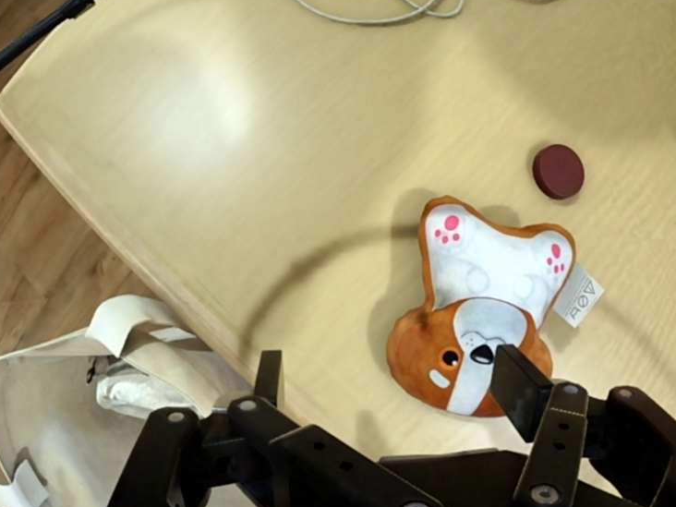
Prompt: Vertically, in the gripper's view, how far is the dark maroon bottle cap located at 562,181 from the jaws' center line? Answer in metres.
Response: up: 0.073 metres

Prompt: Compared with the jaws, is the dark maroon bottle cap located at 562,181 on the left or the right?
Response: right

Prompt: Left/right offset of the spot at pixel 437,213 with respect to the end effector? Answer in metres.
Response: right: 0.047 metres

